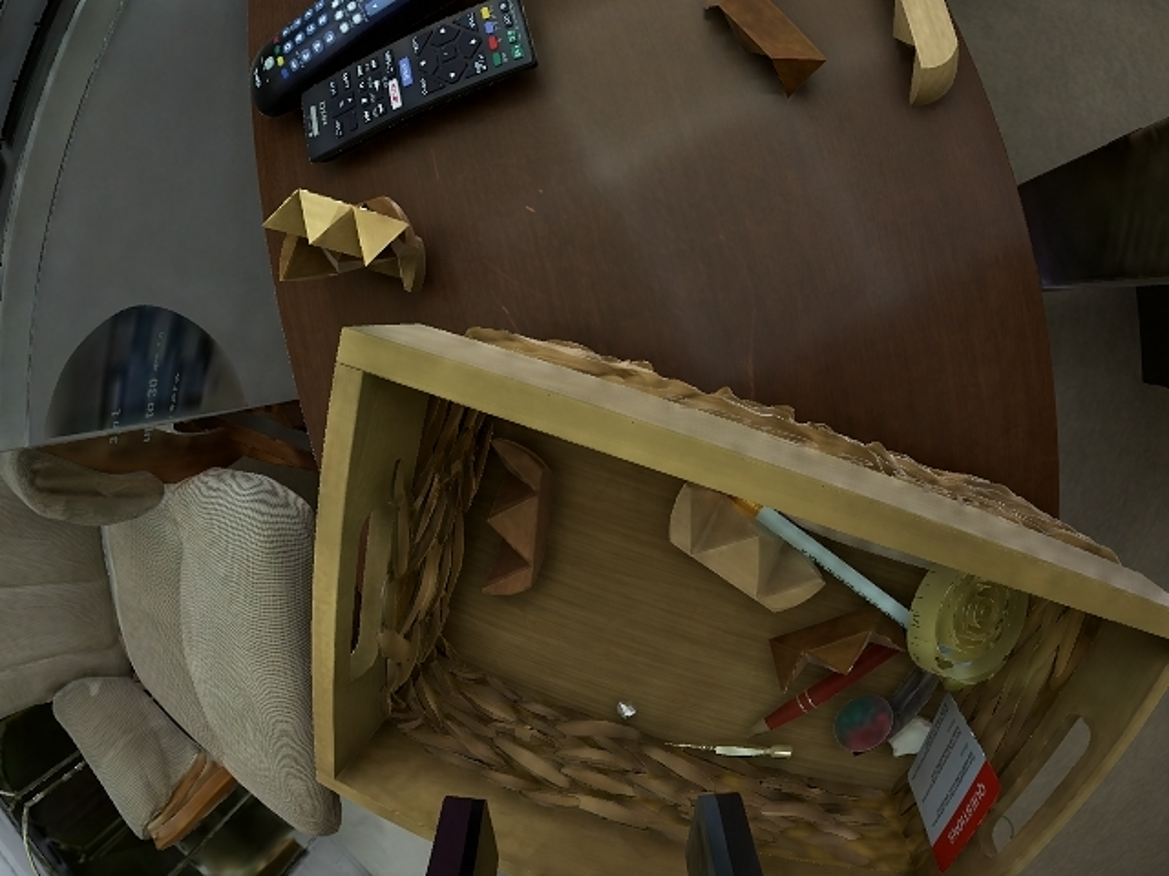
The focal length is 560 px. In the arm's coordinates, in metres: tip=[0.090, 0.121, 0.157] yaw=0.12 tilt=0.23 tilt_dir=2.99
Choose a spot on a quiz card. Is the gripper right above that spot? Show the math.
Quiz card: pixel (959, 783)
Where the gripper would land: (670, 521)
Error right in the image ≈ 0.150 m
Error up in the image ≈ -0.106 m
Image right, in the arm's axes = (cos(yaw), sin(yaw)) = (cos(0.12), sin(0.12)) = (0.993, 0.120)
Image up, in the arm's axes = (-sin(yaw), cos(yaw)) = (-0.120, 0.993)
Move = error right · image right + error up · image up = 0.150 · (0.993, 0.120) + (-0.106) · (-0.120, 0.993) = (0.162, -0.087) m
New position = tip + move = (0.090, 0.121) + (0.162, -0.087) = (0.252, 0.034) m
Length of the move = √(0.162² + (-0.087)²) = 0.184 m
Lined up (within 0.02 m)? 0.184 ≥ 0.02, so no
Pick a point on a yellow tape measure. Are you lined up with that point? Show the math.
Yellow tape measure: pixel (937, 617)
Where the gripper would land: (670, 521)
Error right in the image ≈ 0.120 m
Error up in the image ≈ -0.026 m
Image right, in the arm's axes = (cos(yaw), sin(yaw)) = (cos(0.12), sin(0.12)) = (0.993, 0.120)
Image up, in the arm's axes = (-sin(yaw), cos(yaw)) = (-0.120, 0.993)
Move = error right · image right + error up · image up = 0.120 · (0.993, 0.120) + (-0.026) · (-0.120, 0.993) = (0.122, -0.011) m
New position = tip + move = (0.090, 0.121) + (0.122, -0.011) = (0.212, 0.110) m
Length of the move = √(0.122² + (-0.011)²) = 0.122 m
Lined up (within 0.02 m)? 0.122 ≥ 0.02, so no
